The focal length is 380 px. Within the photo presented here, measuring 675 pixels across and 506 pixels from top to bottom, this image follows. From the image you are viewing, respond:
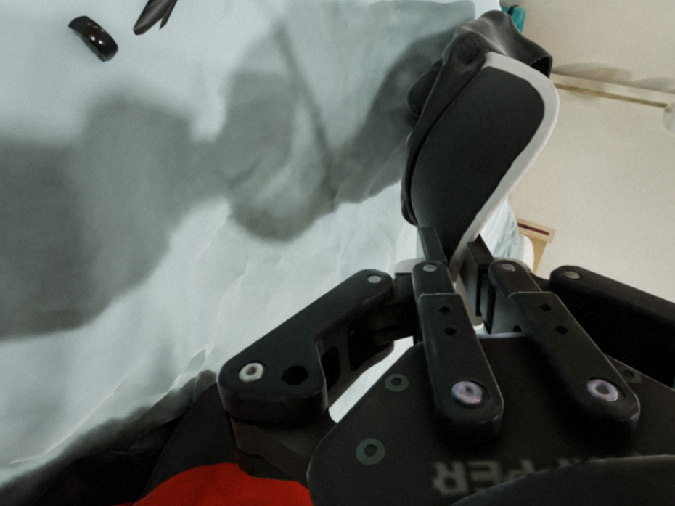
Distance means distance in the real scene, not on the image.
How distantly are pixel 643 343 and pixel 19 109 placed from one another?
168mm

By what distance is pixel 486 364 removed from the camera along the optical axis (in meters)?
0.076

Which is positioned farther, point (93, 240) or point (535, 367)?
point (93, 240)

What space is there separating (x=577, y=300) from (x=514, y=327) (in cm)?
2.6

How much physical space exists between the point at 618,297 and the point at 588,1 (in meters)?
1.849

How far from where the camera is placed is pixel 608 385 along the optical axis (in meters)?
0.068

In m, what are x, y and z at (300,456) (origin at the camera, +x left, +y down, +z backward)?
(0.006, 0.039, -0.079)

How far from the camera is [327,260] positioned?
303mm

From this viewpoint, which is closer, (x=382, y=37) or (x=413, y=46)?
(x=382, y=37)

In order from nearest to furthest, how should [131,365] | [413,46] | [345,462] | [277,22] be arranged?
[345,462]
[131,365]
[277,22]
[413,46]

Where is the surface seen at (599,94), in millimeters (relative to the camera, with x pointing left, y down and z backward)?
(-1155, -701, -1520)

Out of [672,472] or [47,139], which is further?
[47,139]

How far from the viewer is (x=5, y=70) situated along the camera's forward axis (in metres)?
0.092

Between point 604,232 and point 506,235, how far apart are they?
861 millimetres

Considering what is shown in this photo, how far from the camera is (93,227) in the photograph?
11.7cm

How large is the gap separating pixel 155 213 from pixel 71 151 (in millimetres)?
47

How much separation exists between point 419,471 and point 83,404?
0.118m

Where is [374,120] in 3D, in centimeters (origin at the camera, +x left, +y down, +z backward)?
(-2.9, -9.9, -28.0)

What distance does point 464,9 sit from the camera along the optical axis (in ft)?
0.945

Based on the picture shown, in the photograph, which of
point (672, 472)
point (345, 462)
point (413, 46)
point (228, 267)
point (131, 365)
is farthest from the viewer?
point (413, 46)

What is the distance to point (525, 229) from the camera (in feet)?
5.587

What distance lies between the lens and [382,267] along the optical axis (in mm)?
365

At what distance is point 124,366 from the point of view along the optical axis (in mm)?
142
